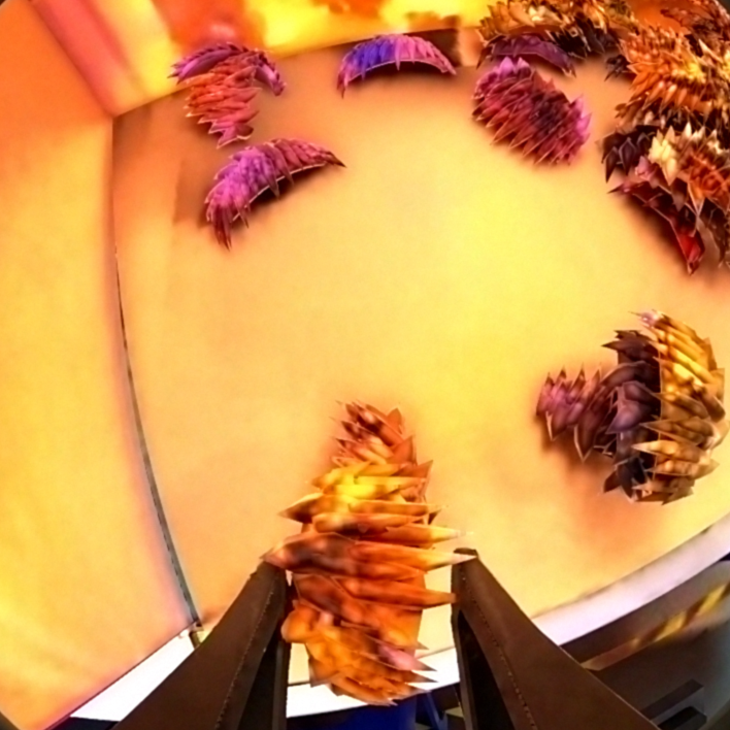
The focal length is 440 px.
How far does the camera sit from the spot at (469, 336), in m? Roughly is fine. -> The depth is 0.18 m.
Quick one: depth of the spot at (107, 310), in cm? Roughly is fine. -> Somewhere near 18 cm.
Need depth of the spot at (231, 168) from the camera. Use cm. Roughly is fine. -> About 18 cm.
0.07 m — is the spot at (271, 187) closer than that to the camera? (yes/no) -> no
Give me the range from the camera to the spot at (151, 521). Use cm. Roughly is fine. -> Its depth is about 17 cm.
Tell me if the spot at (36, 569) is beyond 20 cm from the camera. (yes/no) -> no
